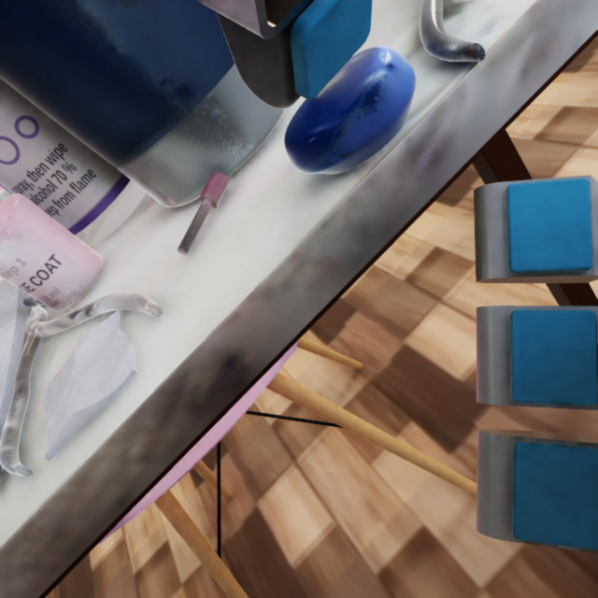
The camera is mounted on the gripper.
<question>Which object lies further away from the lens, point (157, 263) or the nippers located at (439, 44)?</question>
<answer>point (157, 263)</answer>
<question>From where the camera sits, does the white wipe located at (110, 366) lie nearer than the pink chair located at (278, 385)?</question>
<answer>yep</answer>
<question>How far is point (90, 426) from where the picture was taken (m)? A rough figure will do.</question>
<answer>0.14</answer>
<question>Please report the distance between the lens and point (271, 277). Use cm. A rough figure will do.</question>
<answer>13</answer>
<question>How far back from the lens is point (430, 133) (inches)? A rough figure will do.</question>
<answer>5</answer>
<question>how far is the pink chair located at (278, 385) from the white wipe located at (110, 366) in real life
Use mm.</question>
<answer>623</answer>
